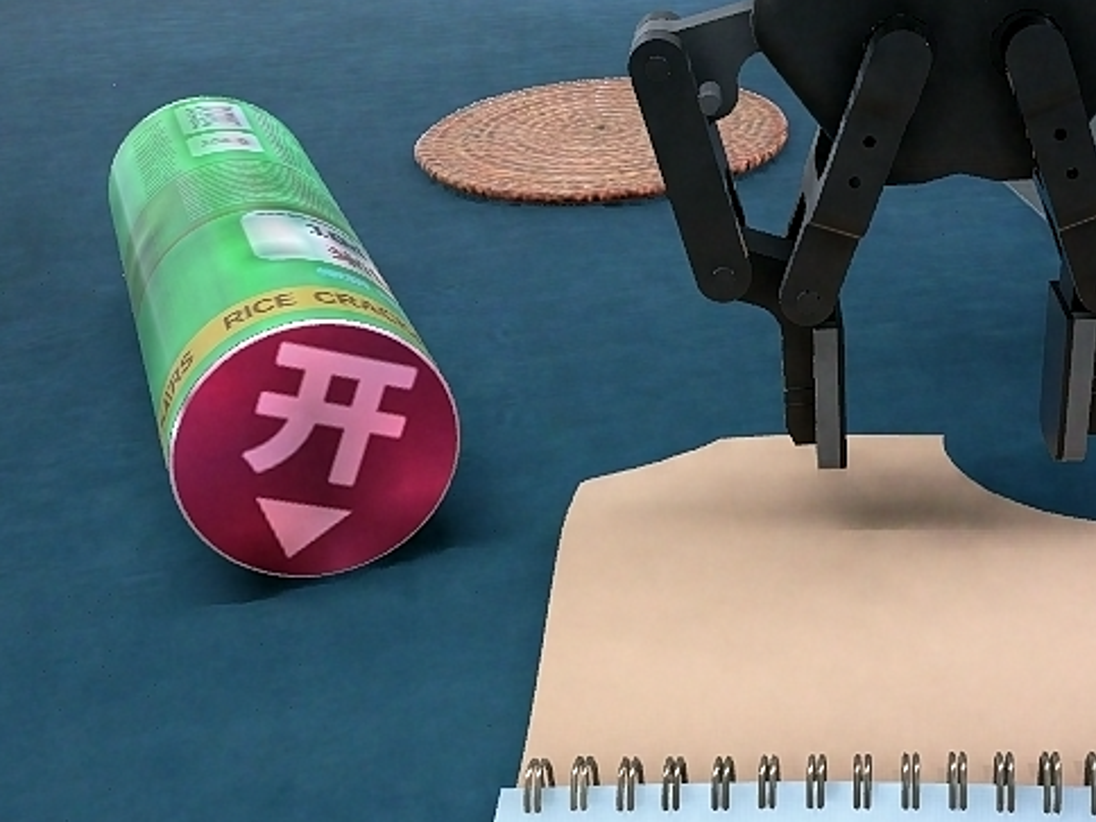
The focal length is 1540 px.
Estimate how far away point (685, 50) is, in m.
0.313
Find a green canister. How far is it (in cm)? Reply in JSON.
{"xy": [347, 447], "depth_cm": 34.9}
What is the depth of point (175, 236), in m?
0.398
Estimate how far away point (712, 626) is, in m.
0.330
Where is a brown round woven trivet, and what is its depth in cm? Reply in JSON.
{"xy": [537, 141], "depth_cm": 63.1}
